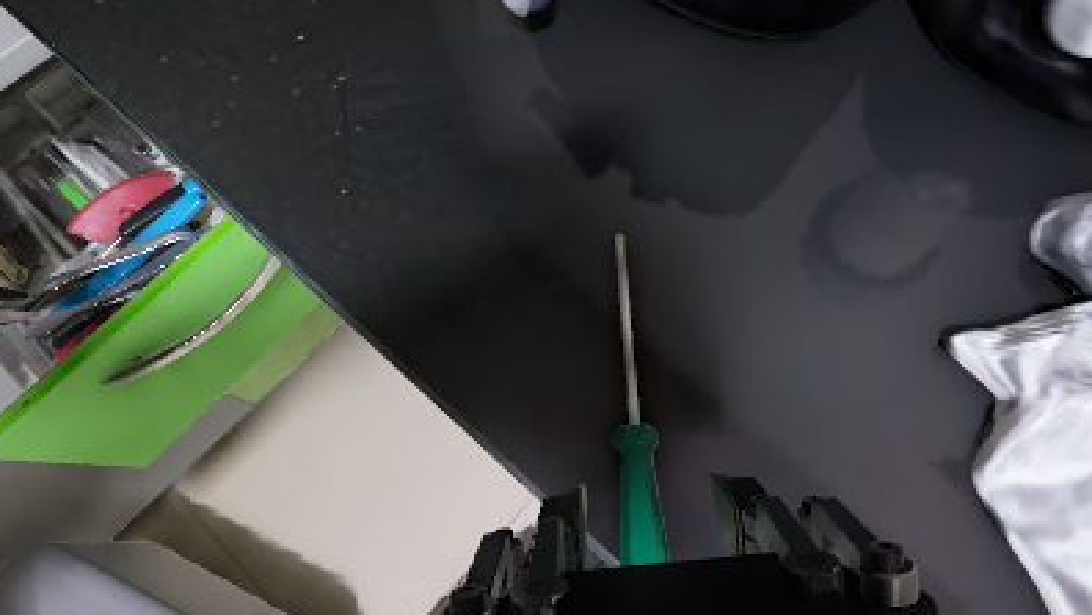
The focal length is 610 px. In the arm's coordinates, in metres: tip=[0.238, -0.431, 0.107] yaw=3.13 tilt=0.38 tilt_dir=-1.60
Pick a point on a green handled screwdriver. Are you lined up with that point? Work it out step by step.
Green handled screwdriver: at (641, 550)
Where the gripper would land: (641, 490)
Offset right in the picture ≈ -0.003 m
Offset up in the picture ≈ -0.023 m
Picture right, in the arm's axes = (cos(yaw), sin(yaw)) = (cos(3.13), sin(3.13)) = (-1.000, 0.012)
Picture up, in the arm's axes = (-sin(yaw), cos(yaw)) = (-0.012, -1.000)
Move = offset right · picture right + offset up · picture up = -0.003 · (-1.000, 0.012) + (-0.023) · (-0.012, -1.000) = (0.003, 0.023) m
New position = tip + move = (0.238, -0.431) + (0.003, 0.023) = (0.241, -0.408) m
Distance to move = √(0.003² + 0.023²) = 0.023 m
Lined up (within 0.02 m)? 0.023 ≥ 0.02, so no
